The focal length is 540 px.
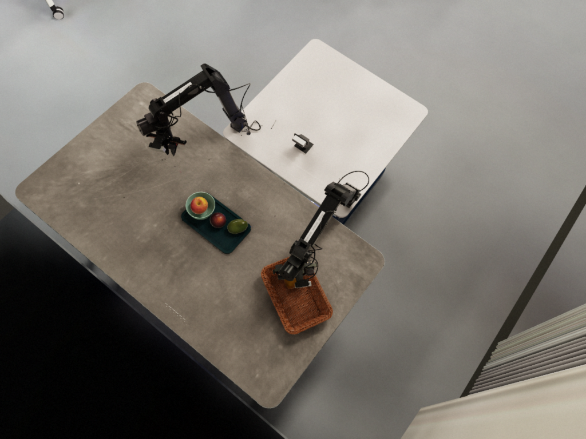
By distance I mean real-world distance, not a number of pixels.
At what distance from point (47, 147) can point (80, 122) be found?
0.251 m

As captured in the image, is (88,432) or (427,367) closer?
(88,432)

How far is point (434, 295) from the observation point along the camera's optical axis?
9.789 ft

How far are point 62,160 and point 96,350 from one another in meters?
1.014

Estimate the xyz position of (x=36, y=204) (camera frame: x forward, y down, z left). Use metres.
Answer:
(2.241, -0.061, 1.067)

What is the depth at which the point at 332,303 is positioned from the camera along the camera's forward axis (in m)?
2.156

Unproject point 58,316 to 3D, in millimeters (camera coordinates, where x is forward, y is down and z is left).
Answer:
(2804, 506, 1222)

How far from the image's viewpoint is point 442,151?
3.358m

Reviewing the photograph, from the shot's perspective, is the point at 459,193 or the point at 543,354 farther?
the point at 459,193

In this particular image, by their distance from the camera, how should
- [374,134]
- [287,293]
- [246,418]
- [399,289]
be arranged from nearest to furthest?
[287,293] → [374,134] → [246,418] → [399,289]

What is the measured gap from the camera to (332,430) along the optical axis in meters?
2.670

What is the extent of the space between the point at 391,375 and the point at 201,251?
1261 millimetres

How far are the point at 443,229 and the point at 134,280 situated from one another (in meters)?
1.825

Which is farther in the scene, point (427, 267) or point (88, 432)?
point (427, 267)

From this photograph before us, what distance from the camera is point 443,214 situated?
125.39 inches

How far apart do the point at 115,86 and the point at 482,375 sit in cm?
273.4

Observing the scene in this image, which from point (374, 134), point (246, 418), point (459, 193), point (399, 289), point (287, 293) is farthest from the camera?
point (459, 193)

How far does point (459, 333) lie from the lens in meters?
2.907

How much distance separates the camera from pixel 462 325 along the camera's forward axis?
292.6 cm

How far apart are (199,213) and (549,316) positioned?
6.695 feet

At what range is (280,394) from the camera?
200.5 centimetres

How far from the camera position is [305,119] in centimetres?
248.2

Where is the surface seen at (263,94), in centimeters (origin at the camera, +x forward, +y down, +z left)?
(252.4, -58.9, 13.8)
